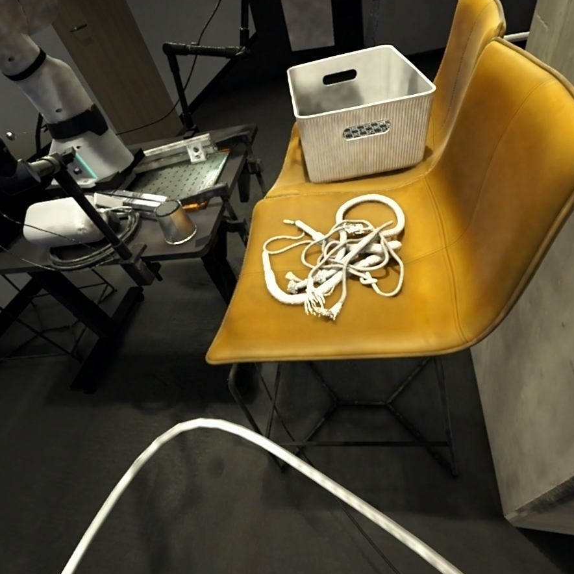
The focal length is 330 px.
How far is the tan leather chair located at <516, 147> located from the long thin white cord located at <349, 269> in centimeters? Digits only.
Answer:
29.6
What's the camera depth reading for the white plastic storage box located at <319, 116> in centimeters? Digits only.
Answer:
67.9
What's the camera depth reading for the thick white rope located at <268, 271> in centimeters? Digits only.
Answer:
65.0
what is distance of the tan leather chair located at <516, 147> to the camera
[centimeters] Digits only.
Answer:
38.3
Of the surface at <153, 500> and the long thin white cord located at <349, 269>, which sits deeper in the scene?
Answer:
surface at <153, 500>
